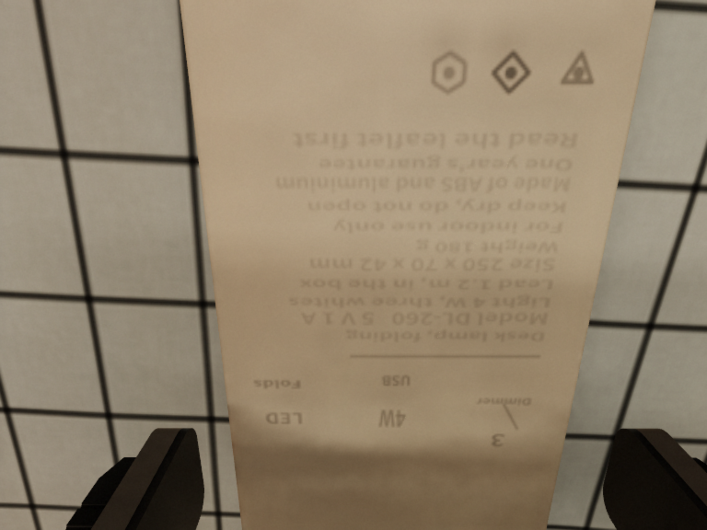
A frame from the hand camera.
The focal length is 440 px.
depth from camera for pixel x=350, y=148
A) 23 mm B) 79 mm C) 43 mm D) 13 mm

B

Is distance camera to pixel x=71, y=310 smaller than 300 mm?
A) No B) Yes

B

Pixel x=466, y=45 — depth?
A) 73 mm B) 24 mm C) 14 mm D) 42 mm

A

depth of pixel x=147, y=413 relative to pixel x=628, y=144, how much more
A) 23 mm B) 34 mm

B

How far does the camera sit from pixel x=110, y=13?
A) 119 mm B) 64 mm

A

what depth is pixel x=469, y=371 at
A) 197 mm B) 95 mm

B

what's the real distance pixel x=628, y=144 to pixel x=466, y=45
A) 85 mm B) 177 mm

A

